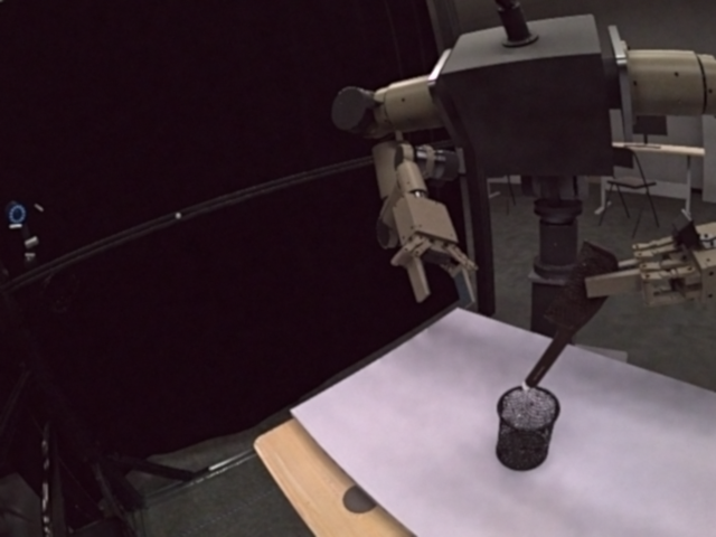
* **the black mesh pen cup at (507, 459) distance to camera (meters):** 0.427
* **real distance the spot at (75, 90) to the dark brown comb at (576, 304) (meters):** 1.459
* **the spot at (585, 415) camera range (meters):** 0.471
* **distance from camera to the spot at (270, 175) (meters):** 1.307
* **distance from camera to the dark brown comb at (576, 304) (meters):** 0.324
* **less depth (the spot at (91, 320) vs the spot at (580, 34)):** spot at (580, 34)
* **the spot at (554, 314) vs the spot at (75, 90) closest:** spot at (554, 314)
